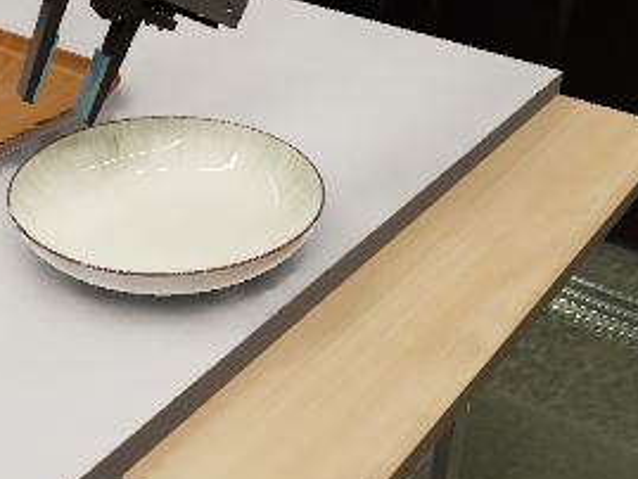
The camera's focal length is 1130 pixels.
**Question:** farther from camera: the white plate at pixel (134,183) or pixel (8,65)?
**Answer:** Pixel (8,65)

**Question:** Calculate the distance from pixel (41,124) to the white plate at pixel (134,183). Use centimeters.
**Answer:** 9.1 cm

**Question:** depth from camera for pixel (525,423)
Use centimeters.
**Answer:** 152.8 cm

